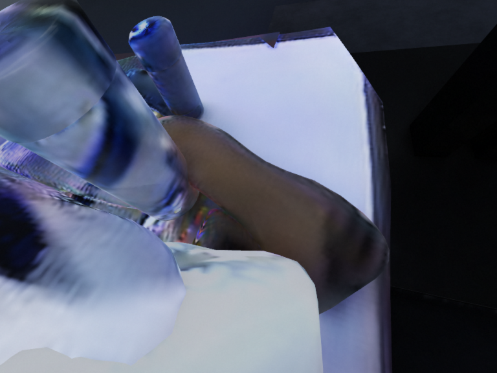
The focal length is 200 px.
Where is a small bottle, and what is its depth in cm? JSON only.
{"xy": [175, 72], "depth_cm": 19.4}
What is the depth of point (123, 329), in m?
0.054
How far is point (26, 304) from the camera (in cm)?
6.4
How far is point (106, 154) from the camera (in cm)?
10.8
